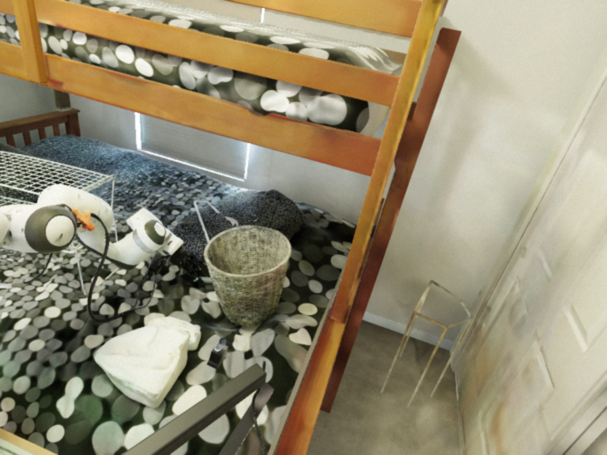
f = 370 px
In this image, the depth of the wicker basket at (246, 296) is roughly one hundred fifteen centimetres.
The estimated depth of pixel (77, 298) from the camera is one hundred twenty-five centimetres.
The vector from pixel (337, 298) to the wicker basket at (246, 296) has a length of twenty-eight centimetres.
